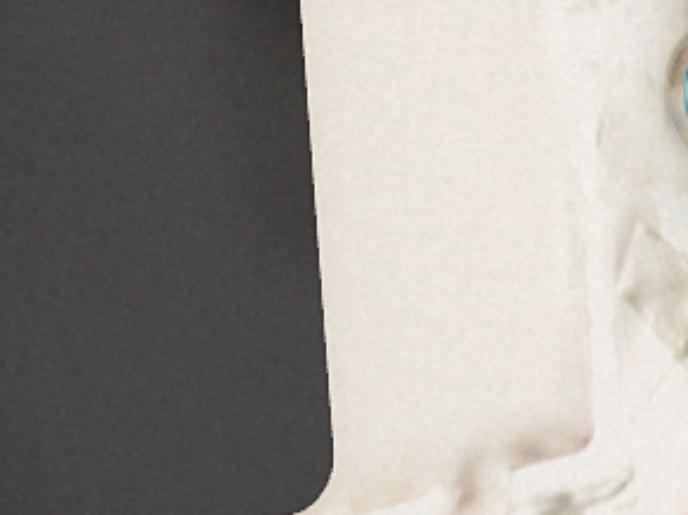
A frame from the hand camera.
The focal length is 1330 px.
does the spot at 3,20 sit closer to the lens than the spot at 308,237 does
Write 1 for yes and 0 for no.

1

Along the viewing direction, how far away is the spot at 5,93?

About 29.9 cm

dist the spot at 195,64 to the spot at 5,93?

About 4.7 cm

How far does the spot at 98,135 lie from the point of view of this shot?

About 31.1 cm

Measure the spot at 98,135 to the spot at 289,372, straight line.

About 7.6 cm

